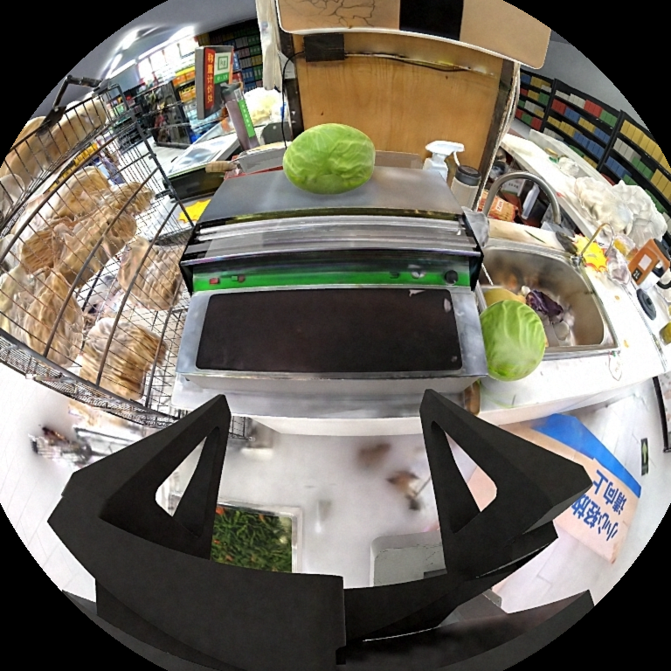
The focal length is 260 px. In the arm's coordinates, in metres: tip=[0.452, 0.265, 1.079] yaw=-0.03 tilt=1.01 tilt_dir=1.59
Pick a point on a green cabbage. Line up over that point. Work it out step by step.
Green cabbage: pixel (310, 164)
Spot straight below the gripper: (346, 457)
Gap right in the image ≈ -0.032 m
Gap up in the image ≈ 0.362 m
Image right, in the arm's axes = (cos(yaw), sin(yaw)) = (cos(-0.03), sin(-0.03)) = (1.000, -0.030)
Image up, in the arm's axes = (-sin(yaw), cos(yaw)) = (0.030, 1.000)
Move = gap right * image right + gap up * image up = -0.032 * (1.000, -0.030) + 0.362 * (0.030, 1.000) = (-0.021, 0.363) m
Goal = tip + move = (0.452, 0.265) + (-0.021, 0.363) = (0.431, 0.628) m
Length of the move = sqrt((-0.021)^2 + 0.363^2) = 0.364 m
Lined up before moving (within 0.02 m)? 0.364 >= 0.02, so no
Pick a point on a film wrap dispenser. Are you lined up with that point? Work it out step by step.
Film wrap dispenser: pixel (376, 280)
Spot straight below the gripper: (346, 457)
Gap right in the image ≈ 0.061 m
Gap up in the image ≈ 0.232 m
Image right, in the arm's axes = (cos(yaw), sin(yaw)) = (cos(-0.03), sin(-0.03)) = (1.000, -0.030)
Image up, in the arm's axes = (-sin(yaw), cos(yaw)) = (0.030, 1.000)
Move = gap right * image right + gap up * image up = 0.061 * (1.000, -0.030) + 0.232 * (0.030, 1.000) = (0.068, 0.230) m
Goal = tip + move = (0.452, 0.265) + (0.068, 0.230) = (0.520, 0.495) m
Length of the move = sqrt(0.068^2 + 0.230^2) = 0.240 m
Lined up (within 0.02 m)? 0.240 >= 0.02, so no
